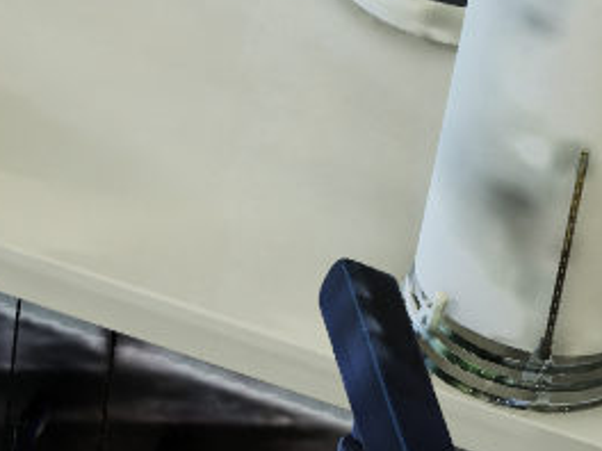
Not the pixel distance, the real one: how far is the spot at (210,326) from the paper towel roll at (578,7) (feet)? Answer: 1.2
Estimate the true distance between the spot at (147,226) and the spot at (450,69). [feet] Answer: 0.9
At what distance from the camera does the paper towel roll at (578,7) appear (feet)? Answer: 8.1
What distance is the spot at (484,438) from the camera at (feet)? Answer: 8.7
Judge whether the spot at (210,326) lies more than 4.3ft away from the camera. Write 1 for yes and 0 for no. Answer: 1
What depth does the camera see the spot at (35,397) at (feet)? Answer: 9.1
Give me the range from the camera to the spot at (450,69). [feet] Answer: 9.6
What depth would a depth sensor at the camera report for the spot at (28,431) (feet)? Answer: 9.0
